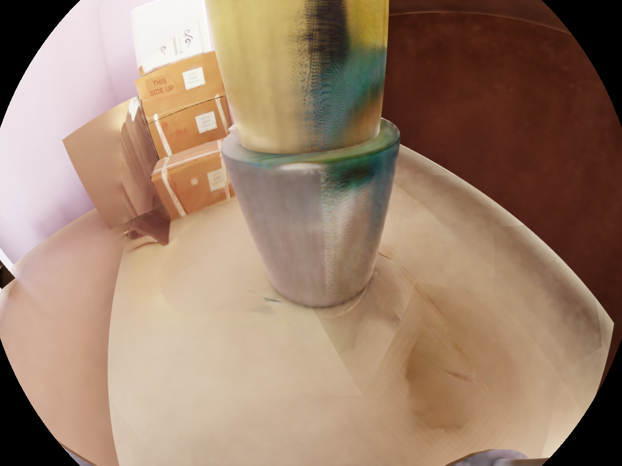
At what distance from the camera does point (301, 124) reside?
22.4 centimetres

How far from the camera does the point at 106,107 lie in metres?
0.704

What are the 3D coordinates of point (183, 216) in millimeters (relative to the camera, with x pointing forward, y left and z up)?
(754, 478, 63)

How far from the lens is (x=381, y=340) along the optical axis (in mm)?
397

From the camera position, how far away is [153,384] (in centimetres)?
32.7

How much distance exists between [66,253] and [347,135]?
1.392 m

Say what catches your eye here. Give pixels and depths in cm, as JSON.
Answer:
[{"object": "grey drum", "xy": [322, 243], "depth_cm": 32.1}]

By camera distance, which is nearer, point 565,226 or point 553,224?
point 565,226

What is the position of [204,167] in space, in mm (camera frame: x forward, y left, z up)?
(686, 359, 223)

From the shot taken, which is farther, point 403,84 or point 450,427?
point 403,84

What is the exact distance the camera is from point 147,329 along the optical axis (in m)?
0.428

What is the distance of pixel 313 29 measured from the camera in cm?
15.0

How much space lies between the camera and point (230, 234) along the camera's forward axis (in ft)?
2.178

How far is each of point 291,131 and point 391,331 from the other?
1.323 feet

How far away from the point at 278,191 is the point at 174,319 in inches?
17.13

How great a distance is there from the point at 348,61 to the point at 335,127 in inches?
3.02

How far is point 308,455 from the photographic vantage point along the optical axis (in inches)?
9.69
